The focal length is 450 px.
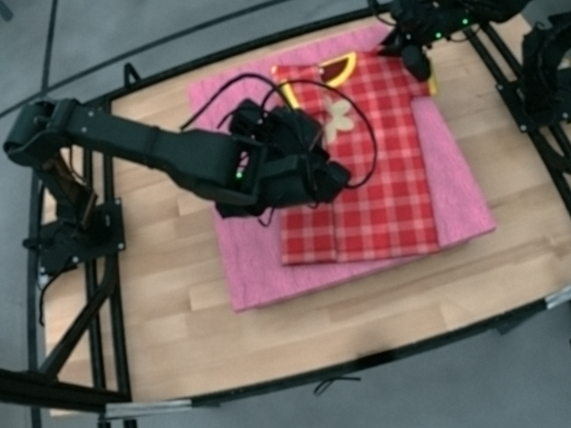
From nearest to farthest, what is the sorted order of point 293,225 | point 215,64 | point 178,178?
1. point 178,178
2. point 293,225
3. point 215,64

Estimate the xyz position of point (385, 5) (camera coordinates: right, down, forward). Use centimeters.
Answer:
(25.0, -49.5, 99.8)

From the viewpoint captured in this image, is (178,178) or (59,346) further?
(59,346)

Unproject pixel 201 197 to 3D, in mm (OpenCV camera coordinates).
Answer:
(-98, -19, 520)

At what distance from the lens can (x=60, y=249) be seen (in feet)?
2.815

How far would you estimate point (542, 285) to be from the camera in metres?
0.691

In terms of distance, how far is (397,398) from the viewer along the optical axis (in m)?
1.457

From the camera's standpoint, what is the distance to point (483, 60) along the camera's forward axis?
0.897 metres

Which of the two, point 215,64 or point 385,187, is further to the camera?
point 215,64

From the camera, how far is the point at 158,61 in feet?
7.743

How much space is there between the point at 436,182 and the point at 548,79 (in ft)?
0.969

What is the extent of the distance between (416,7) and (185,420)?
1.512 metres

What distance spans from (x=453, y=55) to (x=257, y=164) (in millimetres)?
642

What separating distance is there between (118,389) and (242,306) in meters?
0.288

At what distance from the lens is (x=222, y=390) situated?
0.712 m

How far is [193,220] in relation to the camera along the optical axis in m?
0.858

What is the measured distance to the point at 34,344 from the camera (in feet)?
5.777

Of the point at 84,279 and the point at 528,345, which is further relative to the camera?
the point at 528,345

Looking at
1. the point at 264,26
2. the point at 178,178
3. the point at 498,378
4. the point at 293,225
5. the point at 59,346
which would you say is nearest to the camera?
the point at 178,178

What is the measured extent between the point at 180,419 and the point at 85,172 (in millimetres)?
1052

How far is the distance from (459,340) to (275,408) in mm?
1008

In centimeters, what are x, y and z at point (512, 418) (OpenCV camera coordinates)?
(81.3, 69.6, 134.8)

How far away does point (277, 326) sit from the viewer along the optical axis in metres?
0.745
